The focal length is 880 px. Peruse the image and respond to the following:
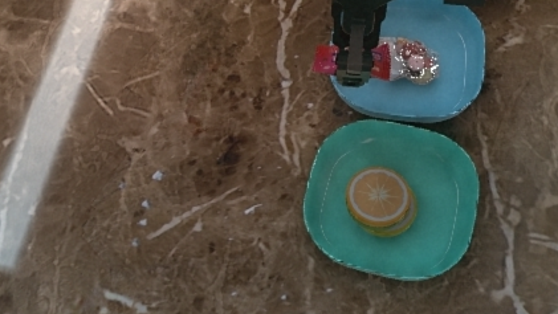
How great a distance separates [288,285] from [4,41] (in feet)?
1.17

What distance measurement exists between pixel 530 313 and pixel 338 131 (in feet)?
0.67

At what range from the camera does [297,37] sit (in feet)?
2.66

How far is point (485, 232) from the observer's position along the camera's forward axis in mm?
716

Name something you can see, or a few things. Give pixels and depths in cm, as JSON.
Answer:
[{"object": "yellow citrus slice", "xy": [411, 208], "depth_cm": 71.3}, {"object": "orange citrus slice", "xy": [371, 202], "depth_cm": 69.7}]

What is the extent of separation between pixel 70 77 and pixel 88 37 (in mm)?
46

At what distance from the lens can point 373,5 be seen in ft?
1.95

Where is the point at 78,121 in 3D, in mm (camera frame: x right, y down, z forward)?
(-177, -32, 771)

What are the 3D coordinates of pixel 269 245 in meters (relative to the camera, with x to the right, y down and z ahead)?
(-0.008, 0.071, 0.713)

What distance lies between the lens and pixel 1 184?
0.74 metres

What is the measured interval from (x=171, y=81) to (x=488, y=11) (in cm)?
29.9

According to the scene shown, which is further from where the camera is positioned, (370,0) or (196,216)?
(196,216)

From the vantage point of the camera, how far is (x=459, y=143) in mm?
754

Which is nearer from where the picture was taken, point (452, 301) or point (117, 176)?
point (452, 301)

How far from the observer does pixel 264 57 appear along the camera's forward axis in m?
0.80

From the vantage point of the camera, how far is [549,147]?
751mm

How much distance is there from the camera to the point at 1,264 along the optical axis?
2.324 feet

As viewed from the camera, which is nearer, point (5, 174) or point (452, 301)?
point (452, 301)
